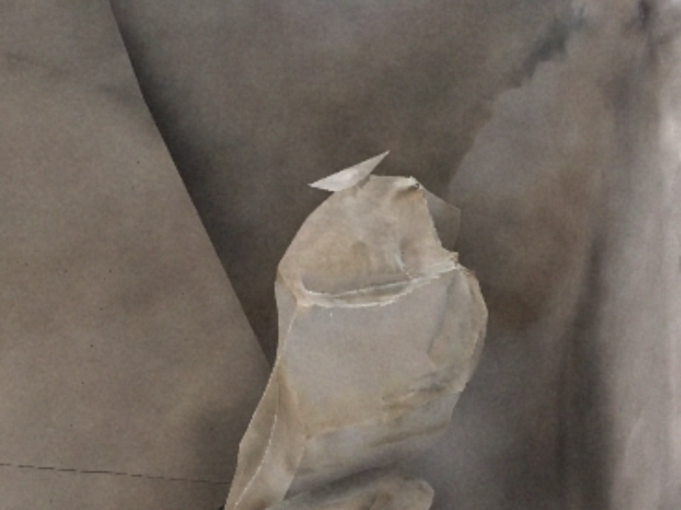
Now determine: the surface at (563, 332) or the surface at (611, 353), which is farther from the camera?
the surface at (563, 332)

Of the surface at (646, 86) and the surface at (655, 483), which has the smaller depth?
the surface at (655, 483)

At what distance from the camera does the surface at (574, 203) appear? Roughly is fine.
23cm

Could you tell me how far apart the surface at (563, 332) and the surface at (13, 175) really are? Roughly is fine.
9cm

